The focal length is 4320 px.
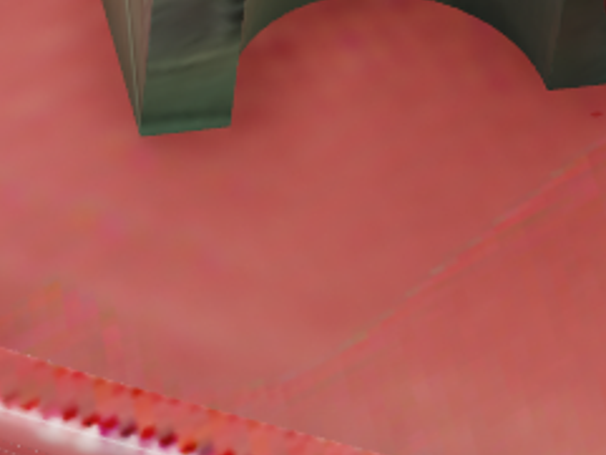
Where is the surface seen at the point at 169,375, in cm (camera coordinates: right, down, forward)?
(-1.4, 1.6, 46.9)

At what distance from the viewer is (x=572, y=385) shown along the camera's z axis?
1.554 feet

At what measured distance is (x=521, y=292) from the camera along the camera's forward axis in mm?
482

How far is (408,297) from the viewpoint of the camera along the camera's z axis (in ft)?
1.575

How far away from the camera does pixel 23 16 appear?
503mm

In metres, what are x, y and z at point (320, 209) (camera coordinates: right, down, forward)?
(0.002, -0.002, 0.487)

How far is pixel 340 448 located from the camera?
44.6 centimetres

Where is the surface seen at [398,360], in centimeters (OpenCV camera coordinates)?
(1.0, 1.5, 47.4)

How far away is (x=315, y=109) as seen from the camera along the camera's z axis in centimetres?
49.7

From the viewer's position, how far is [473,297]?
0.481 m

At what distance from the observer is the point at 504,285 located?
1.583ft

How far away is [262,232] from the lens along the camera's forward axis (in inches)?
19.07
